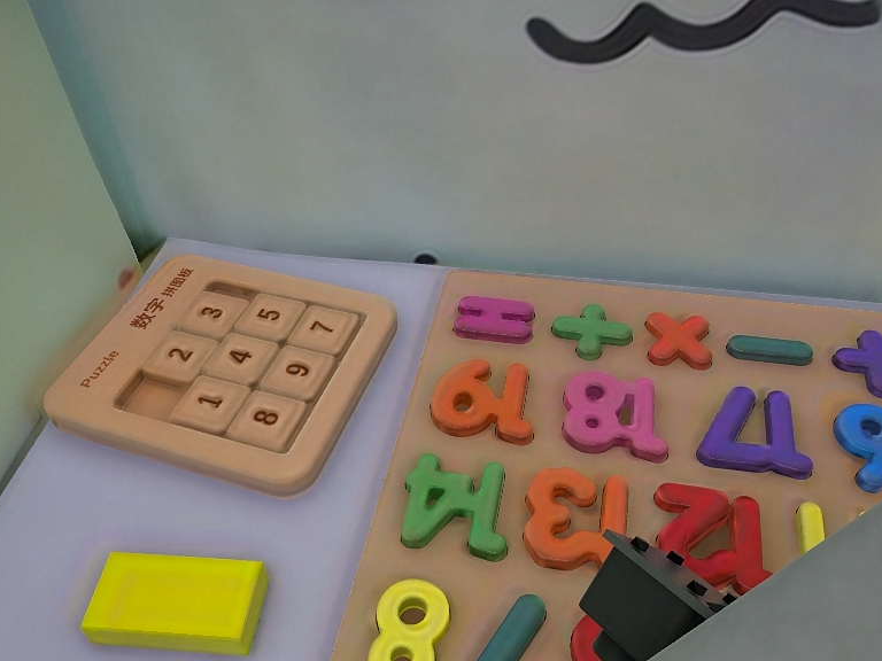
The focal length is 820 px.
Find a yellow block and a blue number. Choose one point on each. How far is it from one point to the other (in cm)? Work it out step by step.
Yellow block: at (125, 604), depth ≈ 29.9 cm
Blue number: at (879, 444), depth ≈ 33.8 cm
Gap in the image plane ≈ 30.0 cm
Depth gap = 33.8 − 29.9 = 3.9 cm
Total distance = √(gap in the image plane² + depth gap²) = √(30.0² + 3.9²) = 30.3 cm
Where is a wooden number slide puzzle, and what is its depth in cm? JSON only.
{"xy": [89, 399], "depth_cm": 37.0}
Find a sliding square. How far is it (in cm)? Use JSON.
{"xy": [208, 319], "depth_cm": 40.5}
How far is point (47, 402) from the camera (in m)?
0.370
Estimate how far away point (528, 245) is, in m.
0.438
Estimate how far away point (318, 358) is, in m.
0.383
